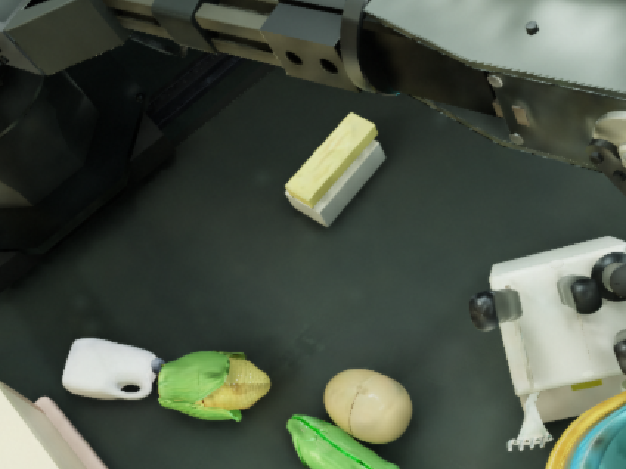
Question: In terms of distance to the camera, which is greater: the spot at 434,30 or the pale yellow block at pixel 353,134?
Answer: The pale yellow block at pixel 353,134 is farther.

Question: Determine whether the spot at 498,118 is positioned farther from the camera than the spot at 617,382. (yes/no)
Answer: no

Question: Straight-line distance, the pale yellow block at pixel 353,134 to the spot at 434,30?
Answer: About 41.5 centimetres apart.

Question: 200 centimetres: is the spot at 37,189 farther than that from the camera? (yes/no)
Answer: no

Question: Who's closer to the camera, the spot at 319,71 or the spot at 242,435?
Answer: The spot at 319,71.

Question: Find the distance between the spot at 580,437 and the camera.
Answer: The spot at 580,437 sits about 44.8 centimetres away.

